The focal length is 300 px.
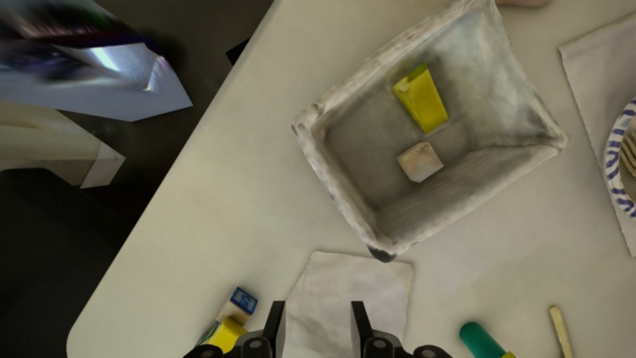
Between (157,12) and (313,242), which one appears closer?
(313,242)

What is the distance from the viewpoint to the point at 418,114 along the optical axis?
29.6 centimetres

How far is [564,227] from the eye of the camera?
32.5cm

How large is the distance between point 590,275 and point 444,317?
0.168 m

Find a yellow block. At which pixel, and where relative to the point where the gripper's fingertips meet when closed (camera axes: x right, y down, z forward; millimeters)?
[420,105], offset (102, -152, 122)

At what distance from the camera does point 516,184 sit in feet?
1.055

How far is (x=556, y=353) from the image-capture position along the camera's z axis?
33.7cm

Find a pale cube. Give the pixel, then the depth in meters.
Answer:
[425,161], 0.283 meters

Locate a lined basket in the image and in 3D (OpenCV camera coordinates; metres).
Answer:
(494,154), at (0.161, -0.022, 0.270)

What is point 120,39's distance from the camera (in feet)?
2.428

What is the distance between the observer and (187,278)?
33.1cm

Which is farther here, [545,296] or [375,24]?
[545,296]

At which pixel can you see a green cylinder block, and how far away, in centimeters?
(474, 342), 30.6 centimeters

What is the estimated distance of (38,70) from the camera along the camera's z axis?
0.531 m

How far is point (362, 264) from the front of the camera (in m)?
0.327

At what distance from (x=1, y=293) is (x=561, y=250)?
3.127ft

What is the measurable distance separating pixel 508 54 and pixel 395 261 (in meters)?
0.219

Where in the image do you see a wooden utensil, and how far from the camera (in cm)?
(558,321), 33.0 cm

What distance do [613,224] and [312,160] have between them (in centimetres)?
34.8

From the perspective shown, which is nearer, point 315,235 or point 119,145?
point 315,235

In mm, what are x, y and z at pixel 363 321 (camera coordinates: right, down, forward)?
(22, 70, 145)

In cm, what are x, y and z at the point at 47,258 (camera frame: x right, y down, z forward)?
(-53.8, 15.9, 58.9)

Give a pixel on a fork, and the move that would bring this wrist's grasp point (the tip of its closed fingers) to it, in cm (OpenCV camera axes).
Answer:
(630, 155), offset (32.7, -10.4, 14.0)
